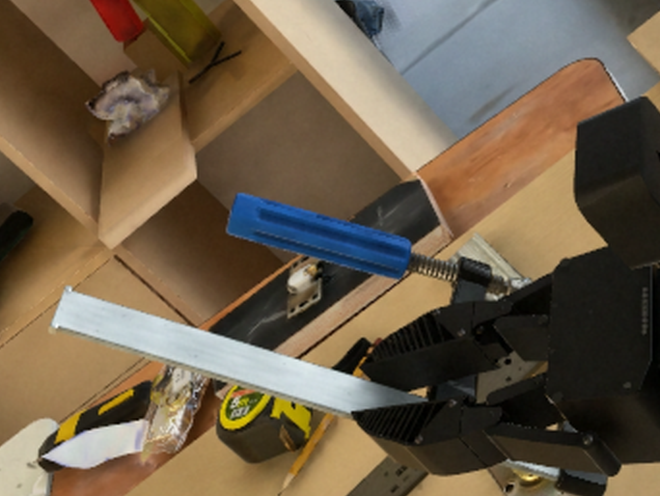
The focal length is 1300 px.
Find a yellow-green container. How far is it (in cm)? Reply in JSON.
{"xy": [201, 33], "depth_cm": 205.3}
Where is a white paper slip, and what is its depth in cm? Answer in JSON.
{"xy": [95, 452], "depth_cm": 116.6}
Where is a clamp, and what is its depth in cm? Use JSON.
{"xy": [292, 377], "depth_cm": 62.8}
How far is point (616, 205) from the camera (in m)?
0.462
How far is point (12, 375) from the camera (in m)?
1.973
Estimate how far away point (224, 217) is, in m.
2.345
